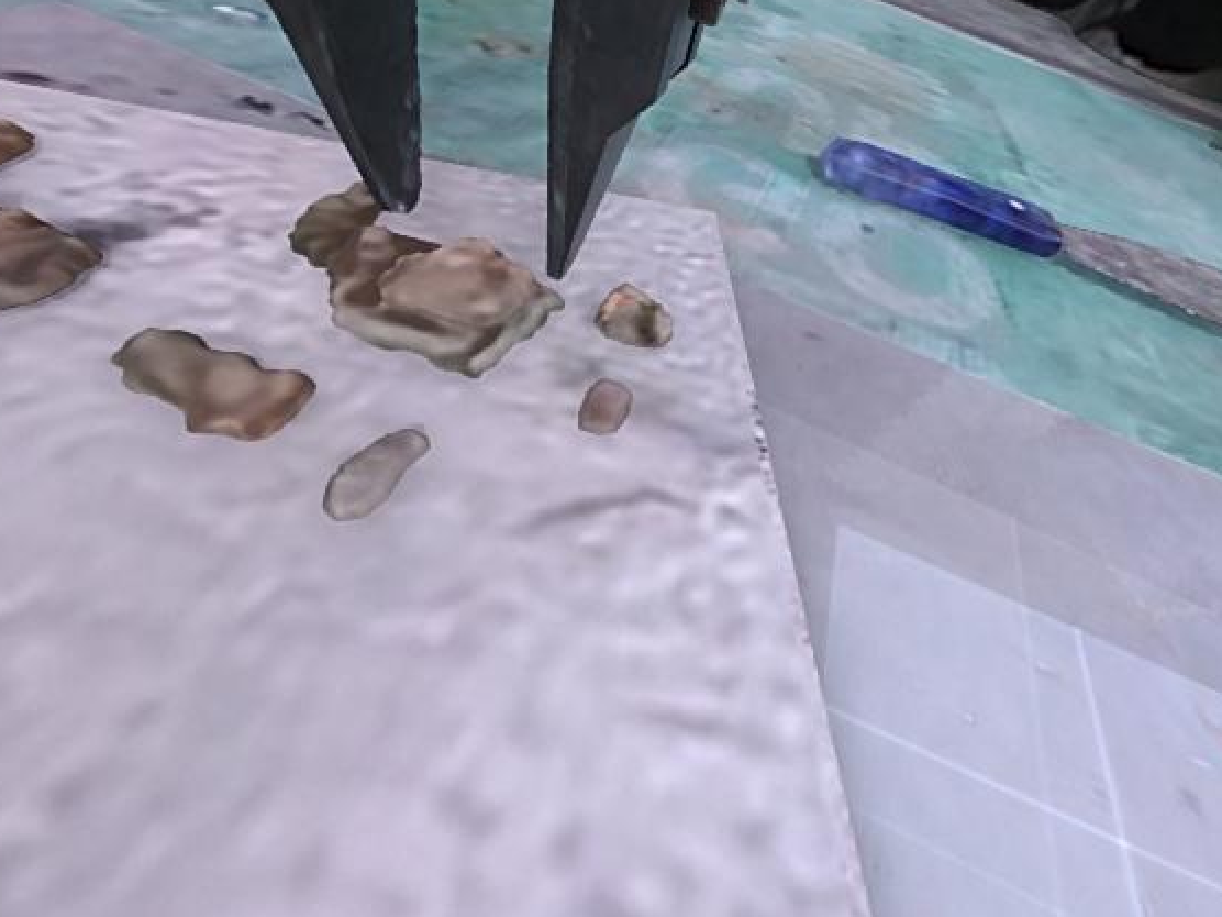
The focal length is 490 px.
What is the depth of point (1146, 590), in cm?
11.4
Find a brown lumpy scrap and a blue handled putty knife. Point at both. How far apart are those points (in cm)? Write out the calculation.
Brown lumpy scrap: pixel (174, 366), depth ≈ 8.2 cm
Blue handled putty knife: pixel (1031, 238), depth ≈ 21.2 cm
Gap across the image ≈ 25.8 cm
Depth gap = 21.2 − 8.2 = 13.0 cm
Total distance = √(gap across the image² + depth gap²) = √(25.8² + 13.0²) = 28.9 cm
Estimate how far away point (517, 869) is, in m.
0.058
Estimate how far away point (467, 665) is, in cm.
6.9
